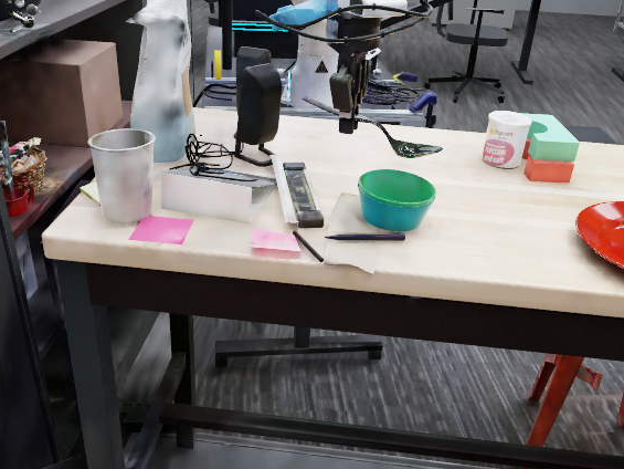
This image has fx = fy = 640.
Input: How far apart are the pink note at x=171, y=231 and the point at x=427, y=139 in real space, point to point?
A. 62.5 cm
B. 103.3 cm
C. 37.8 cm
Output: A
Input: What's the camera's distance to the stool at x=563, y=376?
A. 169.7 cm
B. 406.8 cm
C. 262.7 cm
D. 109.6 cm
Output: A
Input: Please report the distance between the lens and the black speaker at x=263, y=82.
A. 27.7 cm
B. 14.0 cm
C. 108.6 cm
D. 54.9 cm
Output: C
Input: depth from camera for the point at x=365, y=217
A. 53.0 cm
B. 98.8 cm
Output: B
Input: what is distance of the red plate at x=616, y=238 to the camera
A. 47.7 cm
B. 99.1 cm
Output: B
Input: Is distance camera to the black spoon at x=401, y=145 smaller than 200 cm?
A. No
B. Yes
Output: B
